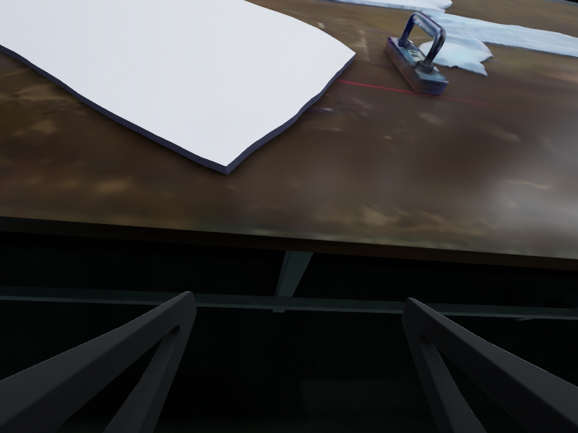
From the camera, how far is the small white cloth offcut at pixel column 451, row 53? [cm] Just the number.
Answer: 51.0
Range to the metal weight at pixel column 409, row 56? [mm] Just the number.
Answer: 416
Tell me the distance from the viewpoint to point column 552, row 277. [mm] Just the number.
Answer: 1236
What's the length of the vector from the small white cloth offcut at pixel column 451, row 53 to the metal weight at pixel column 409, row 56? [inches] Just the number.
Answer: 7.5
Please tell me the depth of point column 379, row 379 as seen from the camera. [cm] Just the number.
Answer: 85.9
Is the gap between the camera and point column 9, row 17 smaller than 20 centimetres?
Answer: nope
